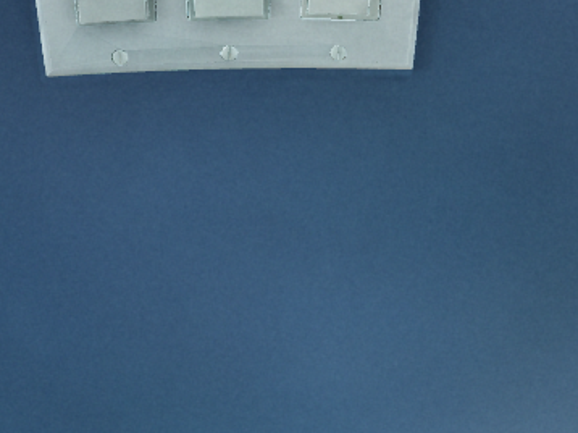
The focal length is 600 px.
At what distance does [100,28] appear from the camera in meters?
0.232

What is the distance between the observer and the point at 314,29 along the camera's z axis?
0.794ft

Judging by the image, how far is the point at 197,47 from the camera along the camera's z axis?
0.242 m

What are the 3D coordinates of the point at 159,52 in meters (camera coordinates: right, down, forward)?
(-0.054, -0.068, 0.241)

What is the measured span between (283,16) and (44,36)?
10.1 centimetres

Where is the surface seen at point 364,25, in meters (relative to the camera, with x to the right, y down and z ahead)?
(0.032, -0.080, 0.243)

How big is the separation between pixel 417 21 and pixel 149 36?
0.113m

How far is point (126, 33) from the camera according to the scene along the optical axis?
0.770ft

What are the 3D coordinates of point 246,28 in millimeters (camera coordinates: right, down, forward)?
(-17, -77, 239)

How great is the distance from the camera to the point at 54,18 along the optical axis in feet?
0.745

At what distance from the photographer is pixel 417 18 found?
245mm

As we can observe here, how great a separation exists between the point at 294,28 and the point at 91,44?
0.085 m

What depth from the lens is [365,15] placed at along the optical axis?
0.786ft

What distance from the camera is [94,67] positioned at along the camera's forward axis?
0.241 metres

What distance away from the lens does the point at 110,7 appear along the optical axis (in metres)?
0.222
